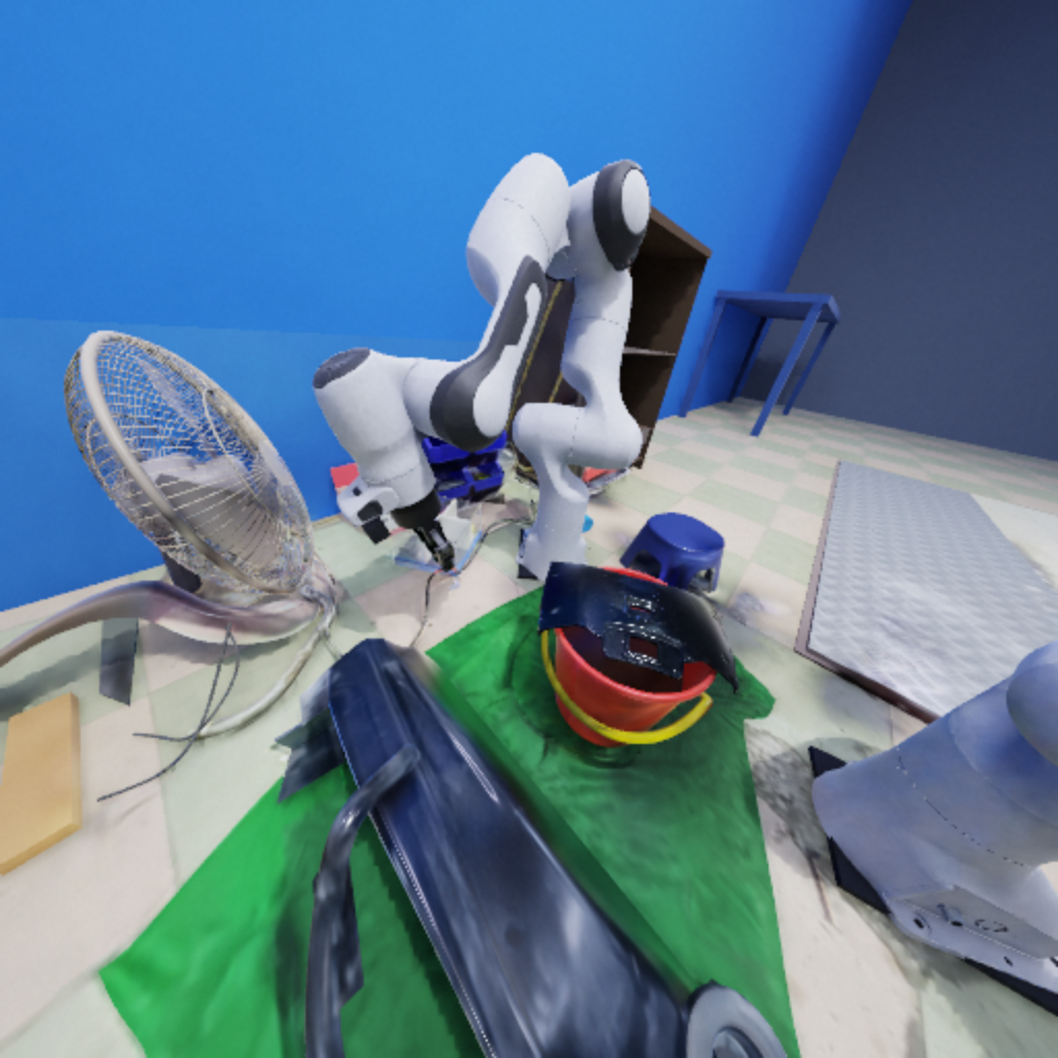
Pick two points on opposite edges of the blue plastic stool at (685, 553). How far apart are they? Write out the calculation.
Actual size: about 20.4 cm
Edge pixels: (638, 534), (720, 567)
Apparent size = sqrt((720 - 638)^2 + (567 - 534)^2) = 88 px
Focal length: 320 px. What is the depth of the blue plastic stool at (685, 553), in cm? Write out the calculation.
Distance from the camera = focal length * actual size / apparent size = 320 * 20.4 / 88 = 74.2 cm
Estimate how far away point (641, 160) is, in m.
1.178
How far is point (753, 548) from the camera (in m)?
1.009
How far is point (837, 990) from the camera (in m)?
0.321
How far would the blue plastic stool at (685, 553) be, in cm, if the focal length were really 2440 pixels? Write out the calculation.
Distance from the camera = focal length * actual size / apparent size = 2440 * 20.4 / 88 = 565.6 cm
